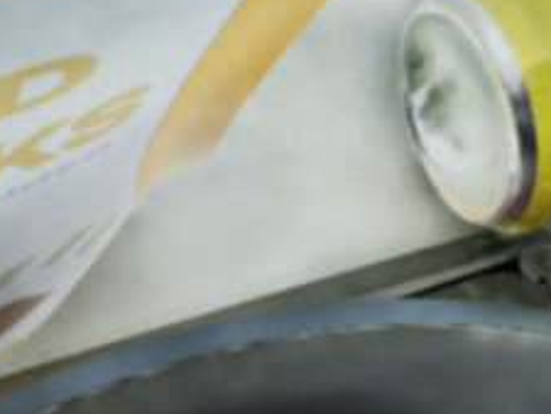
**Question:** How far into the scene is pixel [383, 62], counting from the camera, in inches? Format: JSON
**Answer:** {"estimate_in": 9.0}

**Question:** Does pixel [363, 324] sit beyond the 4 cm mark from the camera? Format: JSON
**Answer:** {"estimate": true}

